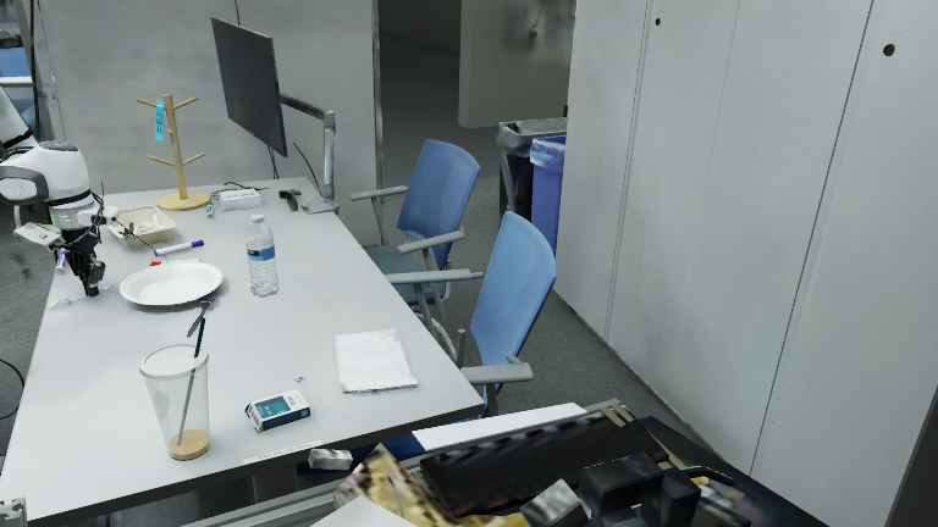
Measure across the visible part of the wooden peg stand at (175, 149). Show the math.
Real size ≈ 36.0 cm
Endpoints: (168, 94), (183, 210)
Size in pixels = √((183 - 168)² + (210 - 94)²) = 117 px
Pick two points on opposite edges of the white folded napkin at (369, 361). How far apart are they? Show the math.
Real size ≈ 13.2 cm
Endpoints: (338, 365), (405, 358)
Size in pixels = √((405 - 338)² + (365 - 358)²) = 67 px
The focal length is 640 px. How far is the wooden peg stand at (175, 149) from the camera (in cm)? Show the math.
Depth = focal length × real size / size in pixels = 640 × 36.0 / 117 = 196.9 cm
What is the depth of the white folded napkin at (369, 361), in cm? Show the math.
Depth = focal length × real size / size in pixels = 640 × 13.2 / 67 = 126.1 cm
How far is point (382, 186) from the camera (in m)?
3.152
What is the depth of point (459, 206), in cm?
218.3
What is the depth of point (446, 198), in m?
2.319
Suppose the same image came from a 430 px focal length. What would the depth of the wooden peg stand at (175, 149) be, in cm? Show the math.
Depth = focal length × real size / size in pixels = 430 × 36.0 / 117 = 132.3 cm
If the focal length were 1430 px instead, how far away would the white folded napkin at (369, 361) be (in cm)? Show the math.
Depth = focal length × real size / size in pixels = 1430 × 13.2 / 67 = 281.7 cm
